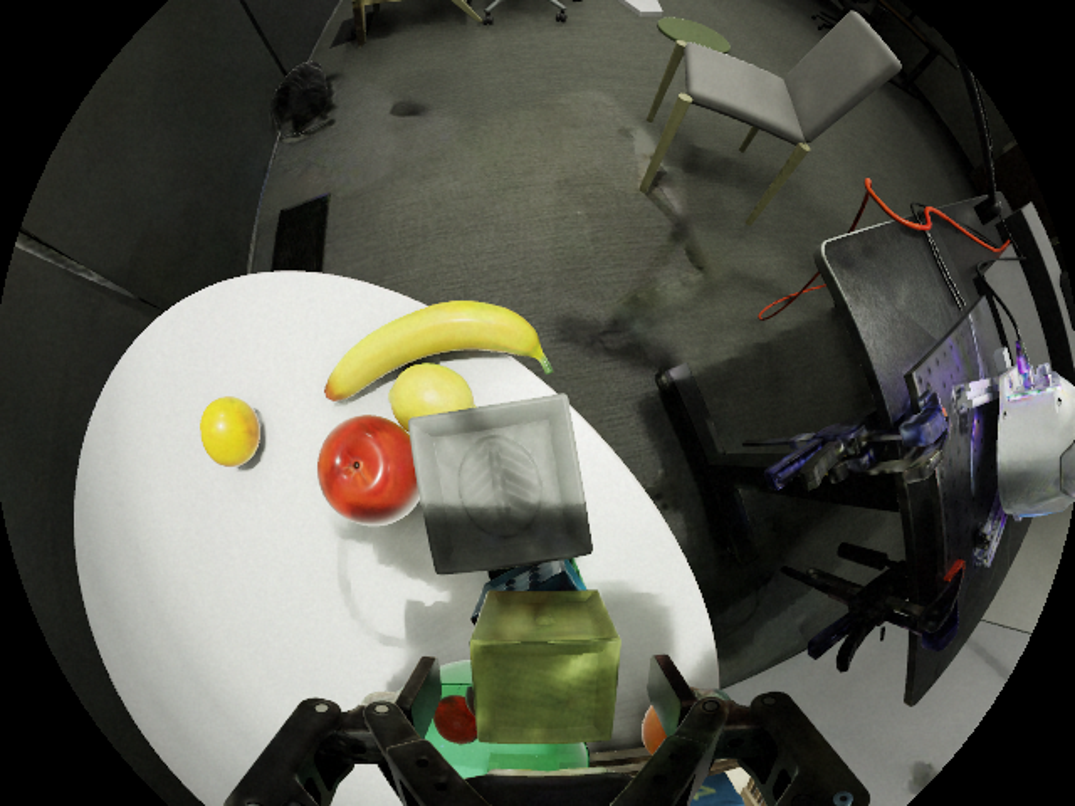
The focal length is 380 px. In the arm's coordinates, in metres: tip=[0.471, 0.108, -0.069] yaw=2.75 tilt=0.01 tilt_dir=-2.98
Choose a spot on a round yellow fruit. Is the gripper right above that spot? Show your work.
Round yellow fruit: pixel (235, 430)
Going straight down, the gripper lands at: (543, 638)
Error right in the image ≈ -0.249 m
Error up in the image ≈ 0.103 m
Image right, in the arm's axes = (cos(yaw), sin(yaw)) = (cos(2.75), sin(2.75)) = (-0.924, 0.382)
Image up, in the arm's axes = (-sin(yaw), cos(yaw)) = (-0.382, -0.924)
Move = error right × image right + error up × image up = -0.249 × (-0.924, 0.382) + 0.103 × (-0.382, -0.924) = (0.191, -0.190) m
Target = tip + move = (0.471, 0.108) + (0.191, -0.190) = (0.662, -0.082) m
Distance to move = √(0.191² + (-0.190)²) = 0.269 m
Lined up (within 0.02 m)? 0.269 ≥ 0.02, so no
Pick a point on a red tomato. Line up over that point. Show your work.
Red tomato: pixel (373, 489)
Going straight down, the gripper lands at: (543, 638)
Error right in the image ≈ -0.099 m
Error up in the image ≈ 0.069 m
Image right, in the arm's axes = (cos(yaw), sin(yaw)) = (cos(2.75), sin(2.75)) = (-0.924, 0.382)
Image up, in the arm's axes = (-sin(yaw), cos(yaw)) = (-0.382, -0.924)
Move = error right × image right + error up × image up = -0.099 × (-0.924, 0.382) + 0.069 × (-0.382, -0.924) = (0.065, -0.102) m
Target = tip + move = (0.471, 0.108) + (0.065, -0.102) = (0.536, 0.006) m
Distance to move = √(0.065² + (-0.102)²) = 0.121 m
Lined up before the move (within 0.02 m)? 0.121 ≥ 0.02, so no
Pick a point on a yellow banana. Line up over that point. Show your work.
Yellow banana: pixel (402, 350)
Going straight down, the gripper lands at: (543, 638)
Error right in the image ≈ -0.098 m
Error up in the image ≈ 0.164 m
Image right, in the arm's axes = (cos(yaw), sin(yaw)) = (cos(2.75), sin(2.75)) = (-0.924, 0.382)
Image up, in the arm's axes = (-sin(yaw), cos(yaw)) = (-0.382, -0.924)
Move = error right × image right + error up × image up = -0.098 × (-0.924, 0.382) + 0.164 × (-0.382, -0.924) = (0.028, -0.189) m
Target = tip + move = (0.471, 0.108) + (0.028, -0.189) = (0.499, -0.081) m
Distance to move = √(0.028² + (-0.189)²) = 0.191 m
Lined up before the move (within 0.02 m)? 0.191 ≥ 0.02, so no
